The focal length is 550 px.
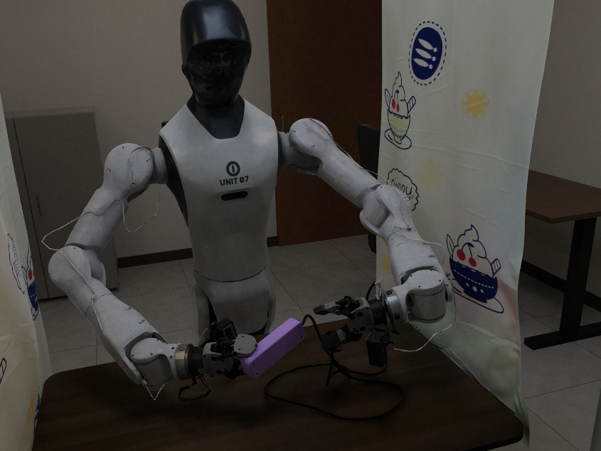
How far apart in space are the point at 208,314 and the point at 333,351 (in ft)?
1.734

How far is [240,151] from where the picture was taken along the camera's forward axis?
1.366 m

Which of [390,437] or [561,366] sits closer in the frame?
[390,437]

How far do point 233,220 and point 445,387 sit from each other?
0.669 meters

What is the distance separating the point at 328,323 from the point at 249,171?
537mm

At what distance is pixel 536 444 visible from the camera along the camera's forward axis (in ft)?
7.156

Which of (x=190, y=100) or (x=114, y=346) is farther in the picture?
(x=190, y=100)

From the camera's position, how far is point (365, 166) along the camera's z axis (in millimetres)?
3023

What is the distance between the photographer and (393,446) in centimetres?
111.6

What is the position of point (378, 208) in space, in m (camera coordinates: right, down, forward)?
(0.197, -0.042, 1.413)

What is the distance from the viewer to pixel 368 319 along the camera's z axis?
1.191m

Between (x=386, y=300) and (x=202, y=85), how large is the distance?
2.151ft

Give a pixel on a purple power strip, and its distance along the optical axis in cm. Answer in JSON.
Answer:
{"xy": [259, 360], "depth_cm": 113.7}

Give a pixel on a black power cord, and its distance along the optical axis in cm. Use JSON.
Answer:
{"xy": [338, 365], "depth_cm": 129.3}

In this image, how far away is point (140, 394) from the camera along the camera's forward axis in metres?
1.300

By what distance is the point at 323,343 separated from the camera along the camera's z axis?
121.7 cm

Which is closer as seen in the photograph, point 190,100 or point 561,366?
point 190,100

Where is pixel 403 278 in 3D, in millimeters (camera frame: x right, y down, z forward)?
(233, 120, 1251)

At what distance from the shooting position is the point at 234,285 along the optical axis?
1.532 metres
